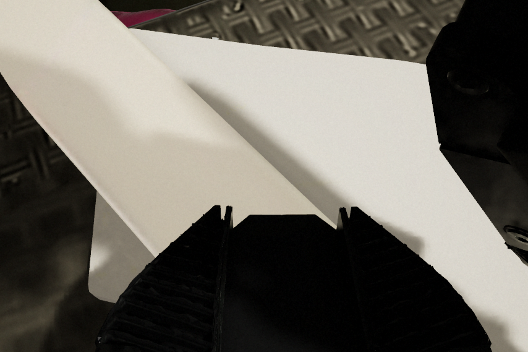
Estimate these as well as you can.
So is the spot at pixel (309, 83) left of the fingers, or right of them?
right
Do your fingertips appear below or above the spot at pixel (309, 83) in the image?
below
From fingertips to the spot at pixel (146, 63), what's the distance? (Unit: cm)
around 9.1 cm
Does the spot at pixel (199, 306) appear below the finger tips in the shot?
yes
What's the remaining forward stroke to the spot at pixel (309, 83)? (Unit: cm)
around 8.1 cm
